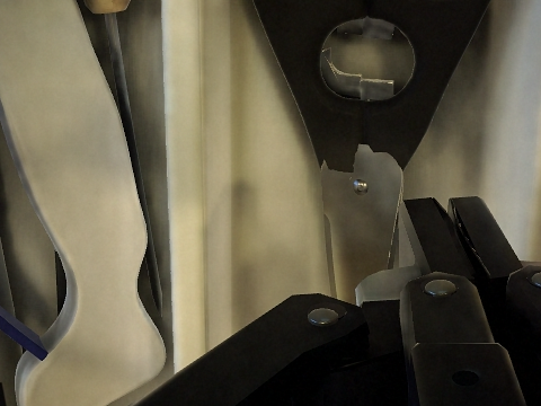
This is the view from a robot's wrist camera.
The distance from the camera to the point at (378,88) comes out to 244 millimeters.
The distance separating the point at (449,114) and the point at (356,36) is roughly 38 millimeters.
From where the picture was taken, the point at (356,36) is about 251 millimeters away.
